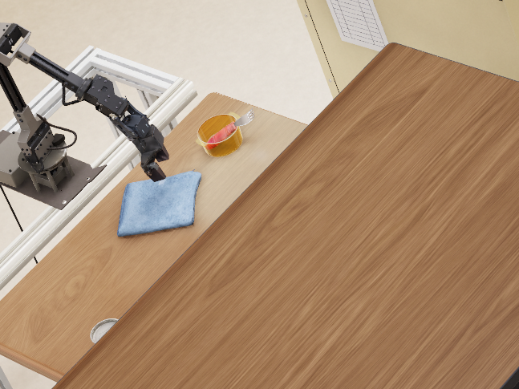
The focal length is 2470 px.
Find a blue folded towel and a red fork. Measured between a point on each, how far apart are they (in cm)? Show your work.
Blue folded towel: pixel (146, 197), depth ≈ 479.6 cm
Red fork: pixel (245, 118), depth ≈ 481.5 cm
Offset across the image ≈ 24.8 cm
Depth offset = 481.5 − 479.6 = 1.9 cm
Total distance = √(offset across the image² + depth offset²) = √(24.8² + 1.9²) = 24.9 cm
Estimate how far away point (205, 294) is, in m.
4.406
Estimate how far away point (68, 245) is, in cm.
479.0
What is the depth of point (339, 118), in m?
4.633
